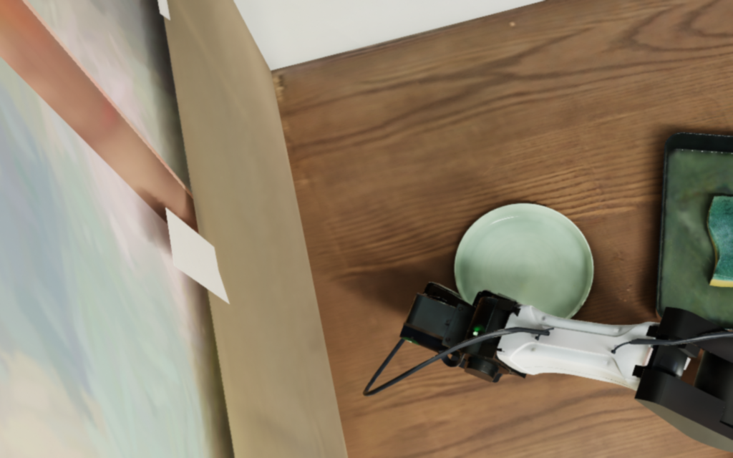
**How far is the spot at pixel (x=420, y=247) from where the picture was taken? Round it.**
The camera is 1.4m from the spot at pixel (x=420, y=247).

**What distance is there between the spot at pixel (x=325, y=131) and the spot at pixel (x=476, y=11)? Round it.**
That's roughly 0.3m.

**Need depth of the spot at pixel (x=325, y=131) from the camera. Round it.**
1.5m from the camera.

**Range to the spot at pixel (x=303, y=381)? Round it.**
About 1.1m.

